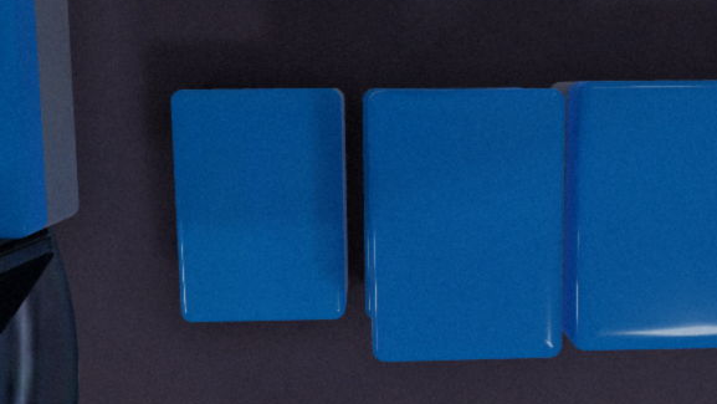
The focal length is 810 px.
1. Give your best guess for how wide the blue tile @ [436, 153] is. Use centimeters. Return JSON.
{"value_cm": 3.6}
2. How far does the blue tile @ [436, 153] extend at its longest? Use centimeters. Return JSON.
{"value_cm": 5.1}
3. What depth does the camera see the blue tile @ [436, 153] at? Use centimeters. Return JSON.
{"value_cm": 14.8}
